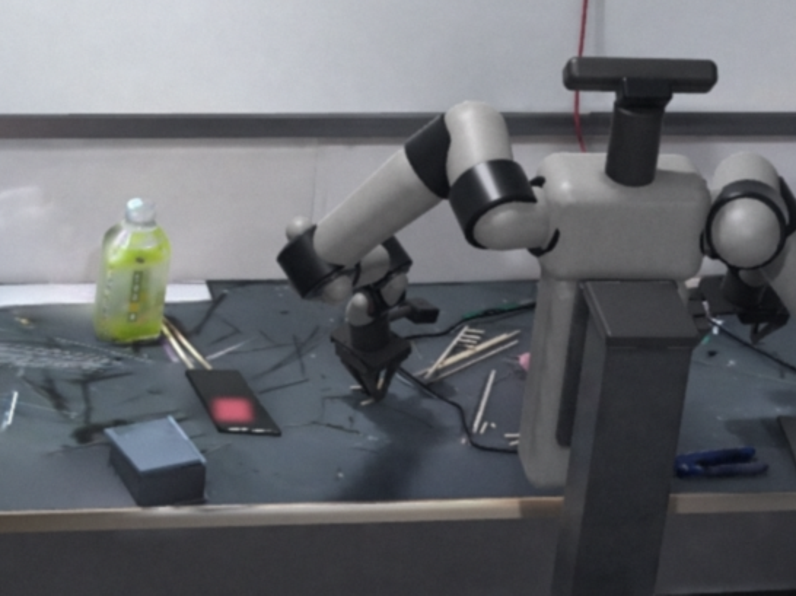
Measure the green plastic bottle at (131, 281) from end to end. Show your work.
Physical size ≈ 17.6 cm
Endpoints: (124, 342), (139, 223)
Apparent size = √((139 - 124)² + (342 - 223)²) = 120 px
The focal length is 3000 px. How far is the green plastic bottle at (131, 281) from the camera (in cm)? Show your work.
Distance = focal length × physical size / apparent size = 3000 × 17.6 / 120 = 440.0 cm
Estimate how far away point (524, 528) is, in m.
4.738
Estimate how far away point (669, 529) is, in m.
4.805
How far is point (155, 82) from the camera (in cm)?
423.4
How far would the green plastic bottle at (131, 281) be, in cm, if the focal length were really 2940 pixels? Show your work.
Distance = focal length × physical size / apparent size = 2940 × 17.6 / 120 = 431.2 cm
